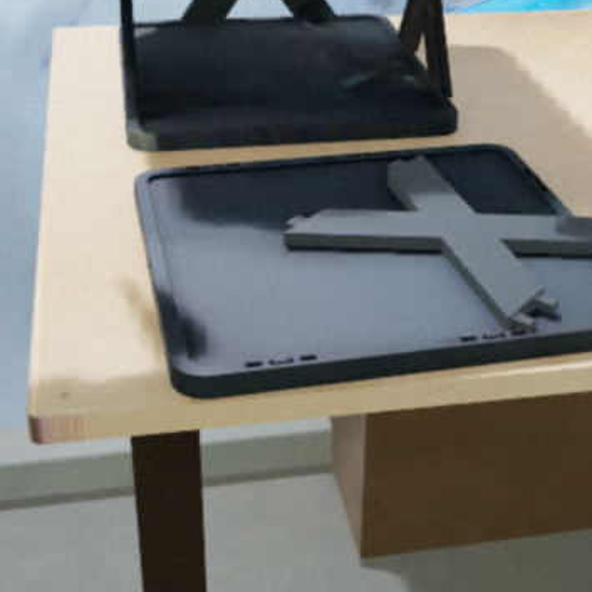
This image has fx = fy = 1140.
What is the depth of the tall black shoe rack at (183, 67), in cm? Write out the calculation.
Real span: about 24.6 cm
Edges: (121, 17), (444, 17)
Span in pixels = 444 - 121 = 323 px
Depth = focal length * real span / span in pixels = 1140 * 24.6 / 323 = 86.8 cm
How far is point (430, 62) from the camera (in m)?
0.912
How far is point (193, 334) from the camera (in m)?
0.590
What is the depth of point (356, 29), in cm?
104.6
